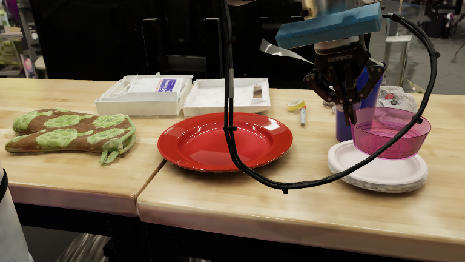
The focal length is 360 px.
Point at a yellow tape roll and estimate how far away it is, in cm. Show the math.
Position in the image: (297, 102)
Edge pixels: (287, 107), (304, 102)
Span in the image = √((304 - 287)² + (107 - 102)²) = 18 px
Real span ≈ 4.2 cm
Distance = focal length × real span / span in the image = 360 × 4.2 / 18 = 84.0 cm
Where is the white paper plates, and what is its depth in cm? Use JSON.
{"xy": [384, 187], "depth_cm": 53.6}
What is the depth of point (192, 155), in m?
0.688
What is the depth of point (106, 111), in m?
0.884
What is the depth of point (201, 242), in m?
0.584
